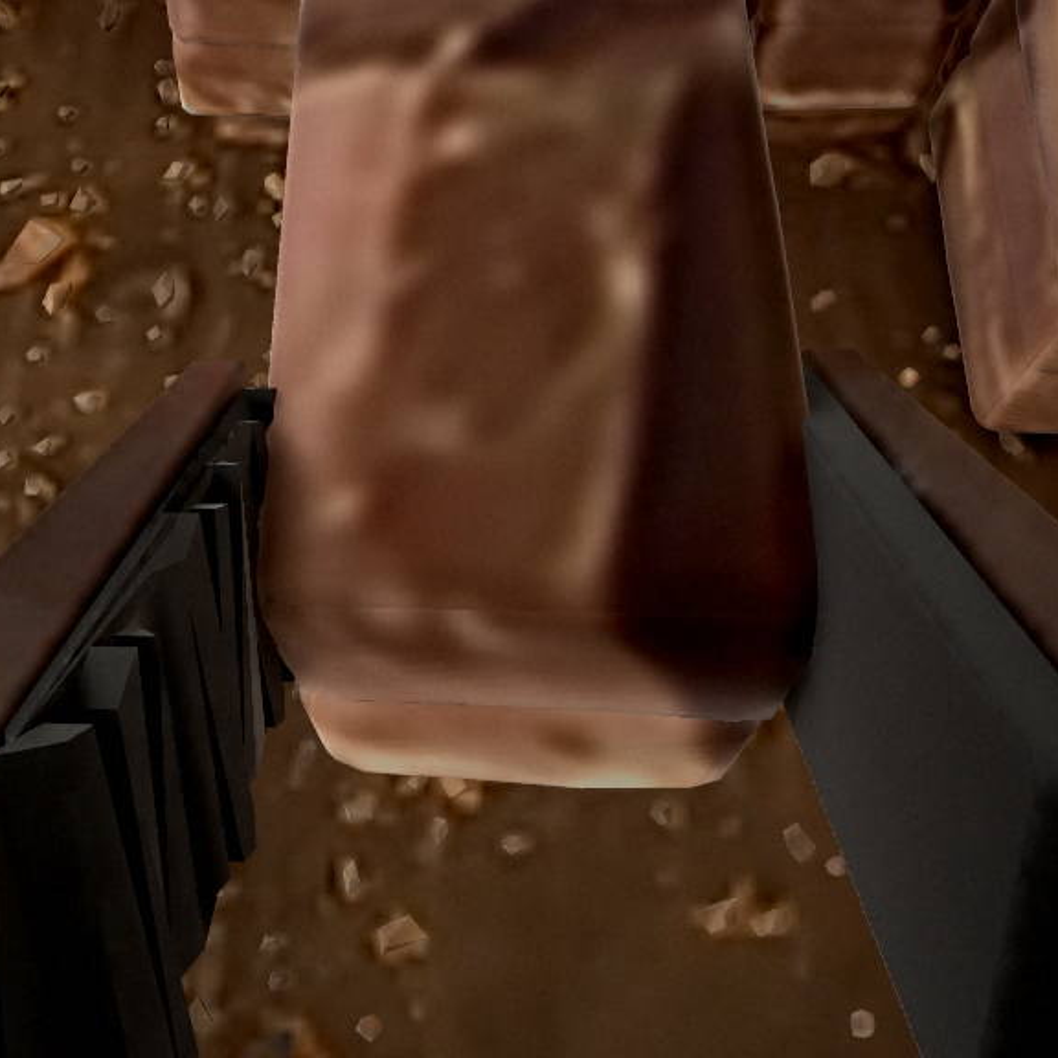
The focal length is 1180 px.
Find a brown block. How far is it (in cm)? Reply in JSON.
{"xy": [551, 498], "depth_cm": 7.1}
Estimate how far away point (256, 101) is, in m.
0.187
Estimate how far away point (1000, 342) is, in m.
0.164
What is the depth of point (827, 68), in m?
0.182
